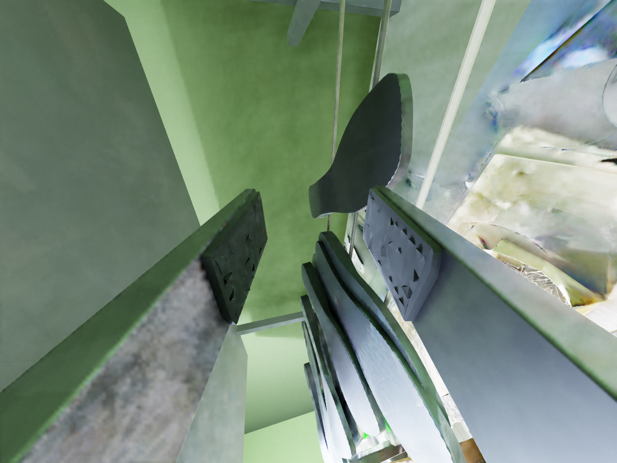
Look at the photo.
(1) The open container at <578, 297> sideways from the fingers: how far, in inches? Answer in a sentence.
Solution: The horizontal offset in the image from the tool tip to the open container is 10.6 inches right.
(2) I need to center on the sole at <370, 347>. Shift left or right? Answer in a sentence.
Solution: The side of the gripper that the sole at <370, 347> is on is the right.
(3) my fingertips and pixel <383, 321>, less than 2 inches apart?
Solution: no
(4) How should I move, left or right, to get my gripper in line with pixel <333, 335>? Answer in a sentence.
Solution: The lateral correction needed for pixel <333, 335> is to the right.
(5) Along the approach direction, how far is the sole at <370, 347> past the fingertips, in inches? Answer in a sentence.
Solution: Counting only the direction the gripper points, the sole at <370, 347> is ahead of the jaw tips by 0.9 inches.
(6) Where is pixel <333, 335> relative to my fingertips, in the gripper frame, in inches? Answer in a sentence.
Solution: The TCP reaches pixel <333, 335> after a tool-frame translation of 1.3 inches right, 9.1 inches down and 3.1 inches forward.
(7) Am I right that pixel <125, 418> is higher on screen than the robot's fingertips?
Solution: No.
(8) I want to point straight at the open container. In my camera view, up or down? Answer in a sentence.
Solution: To face the open container head-on, the arm should shift in its camera frame down.
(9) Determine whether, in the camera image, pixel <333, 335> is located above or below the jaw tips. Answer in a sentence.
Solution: In the camera image, pixel <333, 335> is below the jaw tips.
